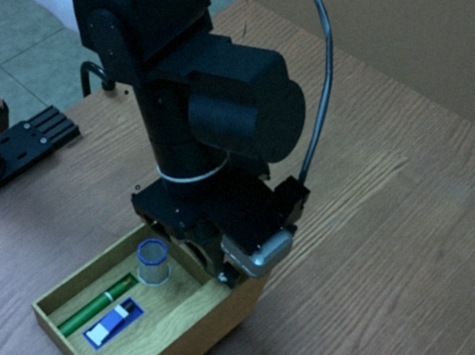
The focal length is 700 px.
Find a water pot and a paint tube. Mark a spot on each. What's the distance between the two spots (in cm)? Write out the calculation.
Water pot: pixel (155, 249), depth ≈ 85.9 cm
Paint tube: pixel (114, 318), depth ≈ 82.3 cm
Difference across the image ≈ 9.0 cm
Depth difference = 85.9 - 82.3 = 3.6 cm
Distance = sqrt(difference across the image^2 + depth difference^2) = sqrt(9.0^2 + 3.6^2) = 9.7 cm
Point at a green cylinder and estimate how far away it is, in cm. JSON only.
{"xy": [98, 305], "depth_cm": 83.4}
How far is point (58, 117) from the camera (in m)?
1.026
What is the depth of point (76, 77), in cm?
215.5
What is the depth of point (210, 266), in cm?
60.3
